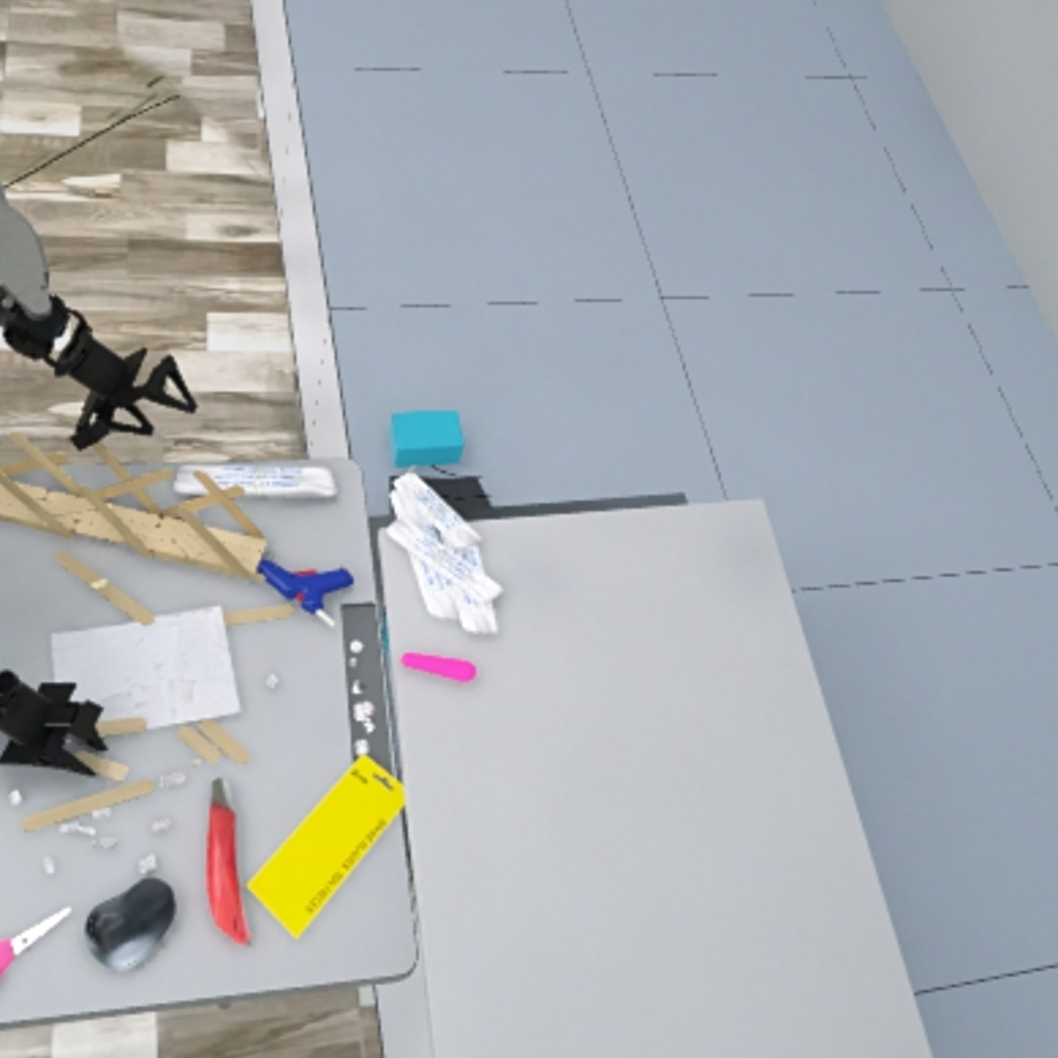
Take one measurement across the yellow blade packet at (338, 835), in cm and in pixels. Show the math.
True size: about 20.7 cm
Endpoints: (272, 911), (391, 776)
Size in pixels = sqrt((391 - 272)^2 + (911 - 776)^2) = 180 px
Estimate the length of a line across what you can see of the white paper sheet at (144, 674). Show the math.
True size: about 14.4 cm
Endpoints: (135, 620), (153, 728)
Size in pixels = sqrt((153 - 135)^2 + (728 - 620)^2) = 109 px
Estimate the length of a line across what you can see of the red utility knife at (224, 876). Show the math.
True size: about 18.1 cm
Endpoints: (213, 780), (231, 938)
Size in pixels = sqrt((231 - 213)^2 + (938 - 780)^2) = 159 px
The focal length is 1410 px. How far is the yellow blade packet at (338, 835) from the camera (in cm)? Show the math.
Depth = focal length * true size / size in pixels = 1410 * 20.7 / 180 = 162.2 cm
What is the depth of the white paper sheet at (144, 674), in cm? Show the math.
Depth = focal length * true size / size in pixels = 1410 * 14.4 / 109 = 186.3 cm
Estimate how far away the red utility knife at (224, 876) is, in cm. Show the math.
Depth = focal length * true size / size in pixels = 1410 * 18.1 / 159 = 160.5 cm
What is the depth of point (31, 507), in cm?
181.4
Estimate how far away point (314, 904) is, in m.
1.640
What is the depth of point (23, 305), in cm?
171.6
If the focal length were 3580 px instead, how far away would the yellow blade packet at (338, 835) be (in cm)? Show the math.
Depth = focal length * true size / size in pixels = 3580 * 20.7 / 180 = 411.7 cm
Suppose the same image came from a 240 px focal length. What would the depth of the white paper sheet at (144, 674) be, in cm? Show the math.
Depth = focal length * true size / size in pixels = 240 * 14.4 / 109 = 31.7 cm
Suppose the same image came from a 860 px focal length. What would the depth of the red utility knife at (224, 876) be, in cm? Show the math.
Depth = focal length * true size / size in pixels = 860 * 18.1 / 159 = 97.9 cm
